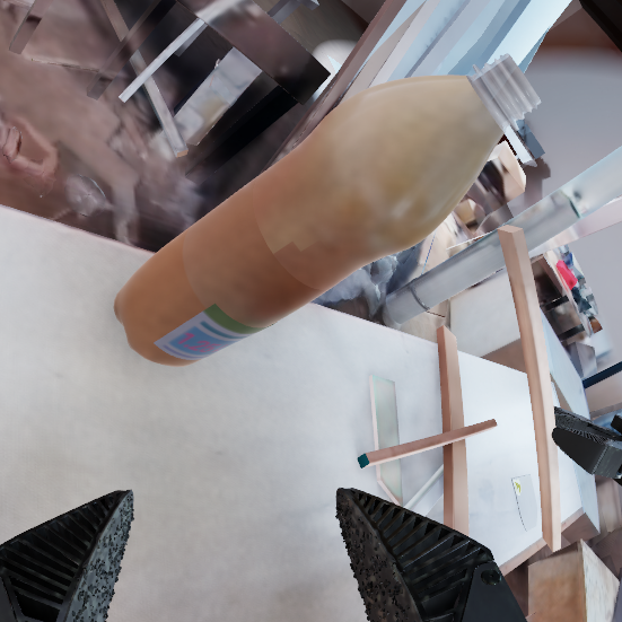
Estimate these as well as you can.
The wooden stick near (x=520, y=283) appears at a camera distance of 0.375 m.
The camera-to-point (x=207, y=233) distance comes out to 0.295 m.
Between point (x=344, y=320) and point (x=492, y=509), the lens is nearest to point (x=344, y=320).
